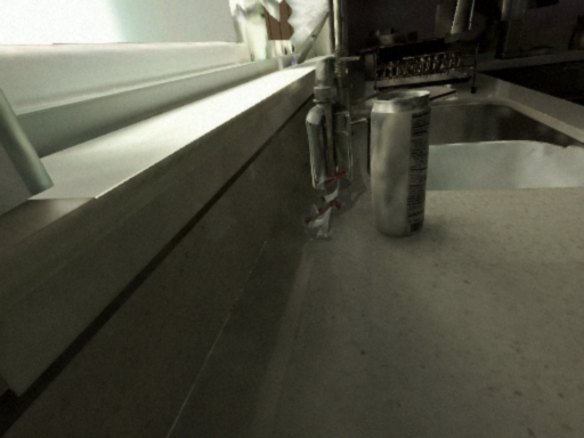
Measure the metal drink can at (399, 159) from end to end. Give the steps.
Real span ~ 16.1 cm
Edges: (397, 239), (401, 91)
Apparent span = sqrt((401 - 397)**2 + (239 - 91)**2) = 148 px
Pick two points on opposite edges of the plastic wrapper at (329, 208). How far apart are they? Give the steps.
Real span ~ 11.4 cm
Edges: (309, 239), (359, 165)
Apparent span = sqrt((359 - 309)**2 + (239 - 165)**2) = 89 px
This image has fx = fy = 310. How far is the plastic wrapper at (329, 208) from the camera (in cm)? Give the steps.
Depth = focal length * real span / apparent span = 310 * 11.4 / 89 = 39.7 cm
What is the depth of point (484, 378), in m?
0.207
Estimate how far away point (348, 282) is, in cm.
30.8
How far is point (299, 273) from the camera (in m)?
0.330
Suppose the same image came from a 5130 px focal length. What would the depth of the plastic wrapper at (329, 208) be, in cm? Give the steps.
Depth = focal length * real span / apparent span = 5130 * 11.4 / 89 = 657.1 cm
